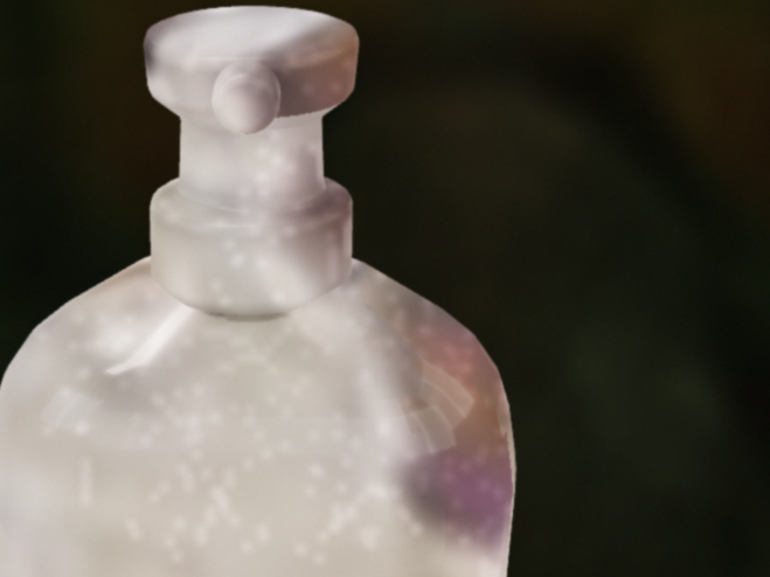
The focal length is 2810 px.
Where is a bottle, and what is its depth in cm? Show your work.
Position in the image: (339, 408)
Endpoints: (26, 338), (476, 338)
Apparent size = 476 - 26 = 450 px
True size: about 7.9 cm
Depth = focal length * true size / apparent size = 2810 * 7.9 / 450 = 49.3 cm
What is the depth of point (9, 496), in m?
0.49
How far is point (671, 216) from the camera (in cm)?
61.8
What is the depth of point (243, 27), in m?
0.47
